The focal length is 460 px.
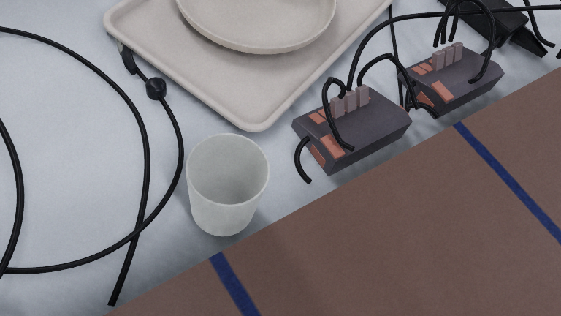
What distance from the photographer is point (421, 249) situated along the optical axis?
339 millimetres

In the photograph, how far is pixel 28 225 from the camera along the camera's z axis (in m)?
0.379

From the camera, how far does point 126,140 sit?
0.434 m

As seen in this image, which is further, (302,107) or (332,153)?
(302,107)

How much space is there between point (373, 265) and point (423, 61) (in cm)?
29.8

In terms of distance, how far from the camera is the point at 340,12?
1.864ft

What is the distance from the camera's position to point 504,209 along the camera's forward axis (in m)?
0.369

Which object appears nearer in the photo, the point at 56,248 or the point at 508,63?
the point at 56,248

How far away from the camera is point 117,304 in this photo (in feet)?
1.179

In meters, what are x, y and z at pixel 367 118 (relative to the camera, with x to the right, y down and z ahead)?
(0.086, -0.039, 0.458)

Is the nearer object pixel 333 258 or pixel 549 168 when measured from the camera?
pixel 333 258

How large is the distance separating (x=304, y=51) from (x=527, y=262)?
1.013 ft

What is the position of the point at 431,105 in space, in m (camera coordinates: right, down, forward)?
(0.163, -0.057, 0.502)

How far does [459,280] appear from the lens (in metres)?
0.331

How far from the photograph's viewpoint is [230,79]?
48.6cm

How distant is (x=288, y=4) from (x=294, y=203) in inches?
10.19

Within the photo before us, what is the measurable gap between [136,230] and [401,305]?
21.5 centimetres

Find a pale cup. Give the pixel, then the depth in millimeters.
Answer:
(226, 175), 409 millimeters
